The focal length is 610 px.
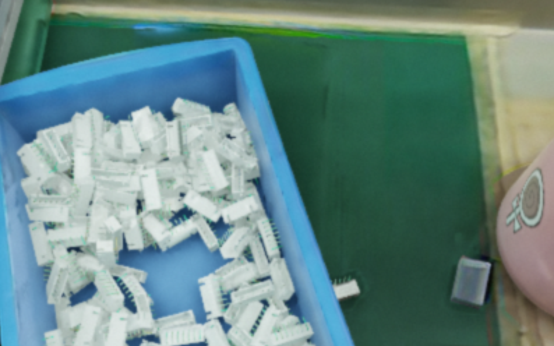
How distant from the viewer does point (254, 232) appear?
30.8 cm

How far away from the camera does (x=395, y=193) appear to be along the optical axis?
33.2 cm

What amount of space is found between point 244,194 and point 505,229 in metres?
0.130

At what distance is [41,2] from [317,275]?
25.5 centimetres

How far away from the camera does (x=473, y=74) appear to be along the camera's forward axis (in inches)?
14.52

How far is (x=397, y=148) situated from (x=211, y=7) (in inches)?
5.77

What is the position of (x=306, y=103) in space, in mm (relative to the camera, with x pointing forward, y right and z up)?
(358, 17, 40)

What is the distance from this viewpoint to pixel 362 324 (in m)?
0.298

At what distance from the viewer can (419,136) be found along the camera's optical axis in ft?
1.144

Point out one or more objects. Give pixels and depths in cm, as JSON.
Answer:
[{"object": "white connector", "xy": [177, 129], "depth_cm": 29.9}, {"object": "pink water bottle", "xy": [550, 243], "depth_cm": 25.9}]

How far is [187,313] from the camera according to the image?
28.4 cm

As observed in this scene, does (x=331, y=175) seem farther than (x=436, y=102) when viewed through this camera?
No

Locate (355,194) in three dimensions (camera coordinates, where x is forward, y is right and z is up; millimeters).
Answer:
(331, 42, -12)

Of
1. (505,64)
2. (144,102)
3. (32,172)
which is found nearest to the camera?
(32,172)

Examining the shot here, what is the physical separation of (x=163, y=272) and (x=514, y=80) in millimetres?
233

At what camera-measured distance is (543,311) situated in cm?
30.2

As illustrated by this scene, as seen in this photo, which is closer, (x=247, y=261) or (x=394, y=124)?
(x=247, y=261)

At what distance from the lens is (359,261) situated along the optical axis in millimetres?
313
